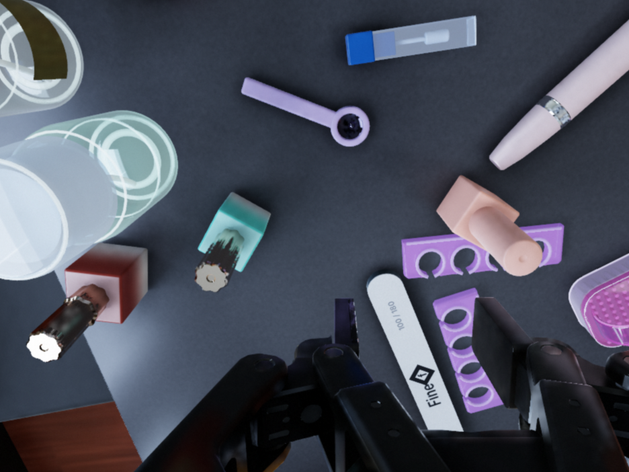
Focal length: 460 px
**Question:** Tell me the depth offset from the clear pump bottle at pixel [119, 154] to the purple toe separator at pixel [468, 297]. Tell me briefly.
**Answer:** It's 87 mm deeper.

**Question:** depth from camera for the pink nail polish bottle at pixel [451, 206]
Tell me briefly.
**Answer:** The depth is 254 mm.

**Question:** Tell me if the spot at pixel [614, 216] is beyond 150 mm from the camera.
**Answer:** yep

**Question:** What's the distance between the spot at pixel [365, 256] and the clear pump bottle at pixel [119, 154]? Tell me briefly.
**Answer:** They're about 152 mm apart.

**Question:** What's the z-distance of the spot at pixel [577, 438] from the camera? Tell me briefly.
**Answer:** Maybe 83 mm.

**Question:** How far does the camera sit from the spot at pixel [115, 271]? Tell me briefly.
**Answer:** 250 mm.

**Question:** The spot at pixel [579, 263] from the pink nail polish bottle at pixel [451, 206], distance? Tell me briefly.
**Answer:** It comes to 100 mm.

